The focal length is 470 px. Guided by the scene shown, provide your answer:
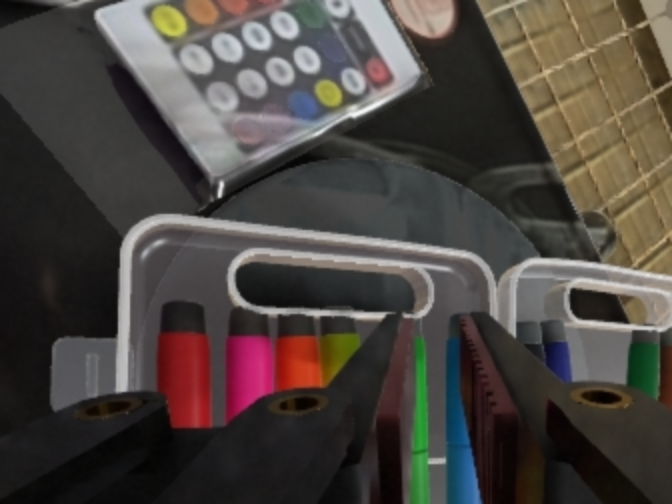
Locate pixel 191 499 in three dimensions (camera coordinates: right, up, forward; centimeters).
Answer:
(-0.9, -1.7, 3.1)

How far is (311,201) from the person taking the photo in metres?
0.151

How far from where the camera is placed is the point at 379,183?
0.520ft

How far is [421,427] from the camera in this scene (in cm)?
12.5

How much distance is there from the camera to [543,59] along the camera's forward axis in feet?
0.892

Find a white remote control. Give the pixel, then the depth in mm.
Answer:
[231,93], 159 mm

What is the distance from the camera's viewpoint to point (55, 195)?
0.486 feet

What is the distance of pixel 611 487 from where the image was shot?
28mm

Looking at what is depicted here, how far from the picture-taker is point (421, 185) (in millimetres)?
162

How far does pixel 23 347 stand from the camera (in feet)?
0.446

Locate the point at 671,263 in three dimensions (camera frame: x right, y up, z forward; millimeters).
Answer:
(215, -8, 265)

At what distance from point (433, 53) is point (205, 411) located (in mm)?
149
